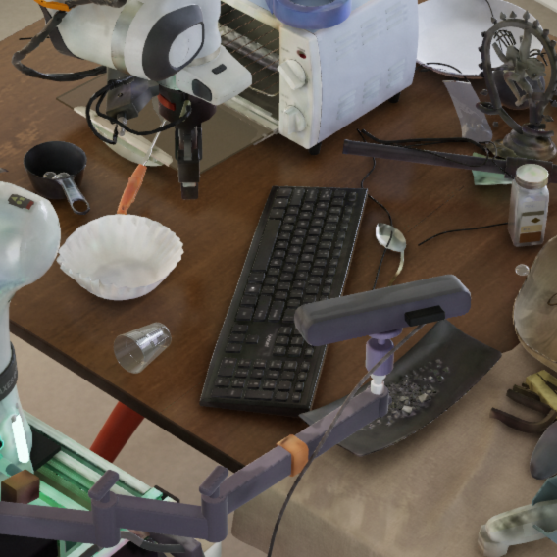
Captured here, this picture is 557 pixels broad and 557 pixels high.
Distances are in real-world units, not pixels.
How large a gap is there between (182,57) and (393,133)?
22.13 inches

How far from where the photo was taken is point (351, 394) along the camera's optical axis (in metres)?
2.003

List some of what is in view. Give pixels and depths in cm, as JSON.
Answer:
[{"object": "white coffee filter", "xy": [143, 252], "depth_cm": 270.0}, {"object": "black keyboard", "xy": [265, 346], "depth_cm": 255.2}, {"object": "dark metal statue", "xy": [538, 140], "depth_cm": 288.0}]

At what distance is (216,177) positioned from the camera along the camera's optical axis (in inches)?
112.39

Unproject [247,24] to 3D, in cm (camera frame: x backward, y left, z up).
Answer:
(-311.3, 4.7, 38.6)

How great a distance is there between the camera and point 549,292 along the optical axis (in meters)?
2.651

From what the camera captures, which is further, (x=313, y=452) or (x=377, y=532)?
(x=377, y=532)

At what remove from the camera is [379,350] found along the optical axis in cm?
204.4

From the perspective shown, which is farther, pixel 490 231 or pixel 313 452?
pixel 490 231

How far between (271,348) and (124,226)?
0.953 feet

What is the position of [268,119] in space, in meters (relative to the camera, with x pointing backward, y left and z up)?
(-2.913, 0.015, 0.226)

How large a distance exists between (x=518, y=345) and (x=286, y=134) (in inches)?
20.11

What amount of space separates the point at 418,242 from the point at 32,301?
1.702 ft

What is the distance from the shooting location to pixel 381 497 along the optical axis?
2.368 metres

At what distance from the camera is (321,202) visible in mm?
2774

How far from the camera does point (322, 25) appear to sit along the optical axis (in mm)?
2775

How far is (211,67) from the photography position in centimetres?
253.3

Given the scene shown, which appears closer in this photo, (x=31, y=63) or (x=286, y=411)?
(x=286, y=411)
